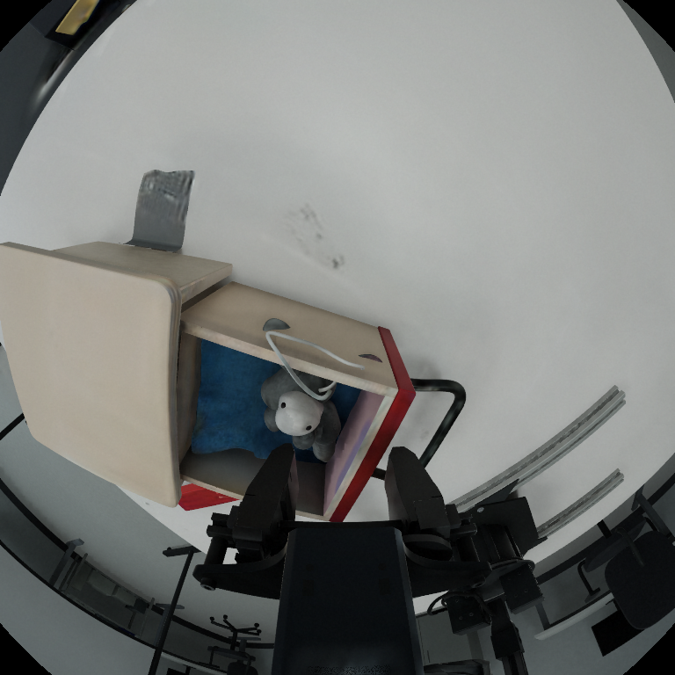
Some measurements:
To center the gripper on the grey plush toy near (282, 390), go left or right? Left.
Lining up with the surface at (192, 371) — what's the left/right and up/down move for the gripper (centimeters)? Left by 8.6 cm, up by 2.7 cm.
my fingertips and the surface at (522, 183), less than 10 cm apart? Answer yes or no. No.
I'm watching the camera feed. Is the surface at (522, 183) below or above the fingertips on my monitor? Above.
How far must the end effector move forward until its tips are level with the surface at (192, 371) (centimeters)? 4.1 cm.
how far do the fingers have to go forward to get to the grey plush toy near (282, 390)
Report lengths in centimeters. 3.6 cm.
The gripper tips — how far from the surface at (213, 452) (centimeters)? 10.7 cm.
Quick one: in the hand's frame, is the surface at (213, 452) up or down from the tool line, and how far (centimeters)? Down by 3.8 cm.
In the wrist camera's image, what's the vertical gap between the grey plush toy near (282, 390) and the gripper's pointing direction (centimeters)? Up by 2.0 cm.
